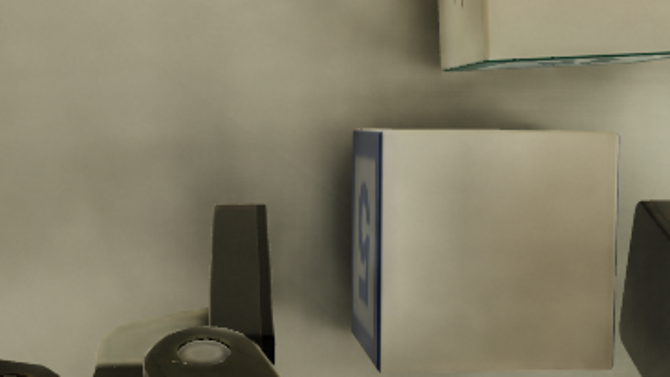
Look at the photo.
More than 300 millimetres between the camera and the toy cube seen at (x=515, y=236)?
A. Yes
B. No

B

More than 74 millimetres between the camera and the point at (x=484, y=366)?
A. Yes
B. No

A

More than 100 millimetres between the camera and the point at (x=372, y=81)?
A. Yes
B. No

A

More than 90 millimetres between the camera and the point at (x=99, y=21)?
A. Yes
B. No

A

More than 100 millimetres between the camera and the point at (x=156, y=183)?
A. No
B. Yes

B

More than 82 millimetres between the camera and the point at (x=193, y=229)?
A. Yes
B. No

A

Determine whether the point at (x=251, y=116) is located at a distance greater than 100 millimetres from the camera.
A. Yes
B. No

A

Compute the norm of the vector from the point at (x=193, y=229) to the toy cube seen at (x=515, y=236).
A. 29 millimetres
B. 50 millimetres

B

